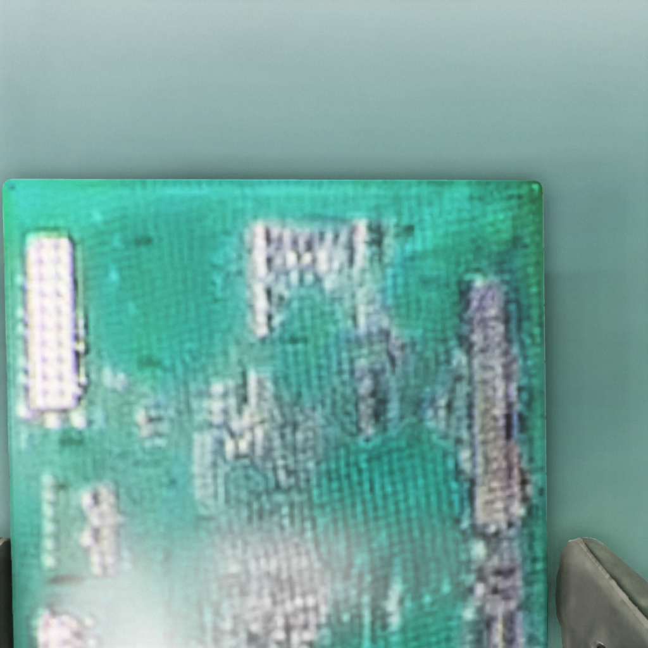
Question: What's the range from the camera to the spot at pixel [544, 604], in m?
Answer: 0.094 m

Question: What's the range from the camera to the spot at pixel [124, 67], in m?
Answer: 0.105 m

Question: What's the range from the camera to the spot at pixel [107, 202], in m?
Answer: 0.088 m

